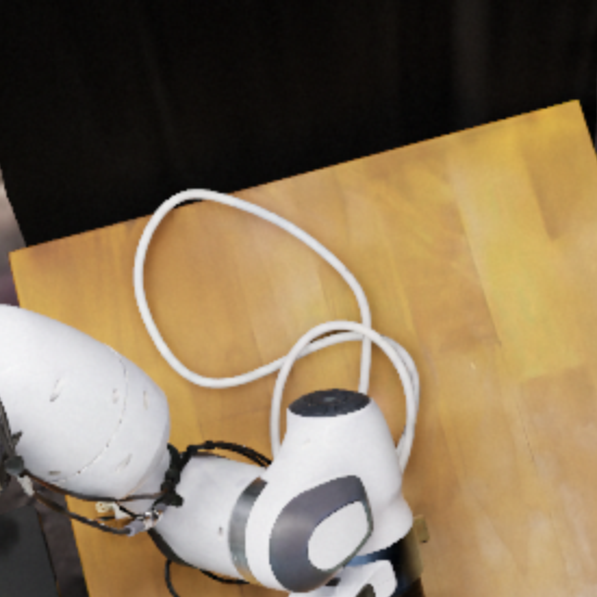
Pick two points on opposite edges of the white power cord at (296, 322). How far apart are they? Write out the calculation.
True size ≈ 15.6 cm
Endpoints: (243, 384), (346, 267)
Apparent size = sqrt((346 - 243)^2 + (384 - 267)^2) = 156 px
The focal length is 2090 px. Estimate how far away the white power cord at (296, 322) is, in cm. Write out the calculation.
Distance = focal length * true size / apparent size = 2090 * 15.6 / 156 = 209.0 cm
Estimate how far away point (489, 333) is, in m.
2.062
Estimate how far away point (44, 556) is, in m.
2.021
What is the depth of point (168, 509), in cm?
173.2
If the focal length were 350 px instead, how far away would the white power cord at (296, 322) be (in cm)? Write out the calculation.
Distance = focal length * true size / apparent size = 350 * 15.6 / 156 = 35.0 cm
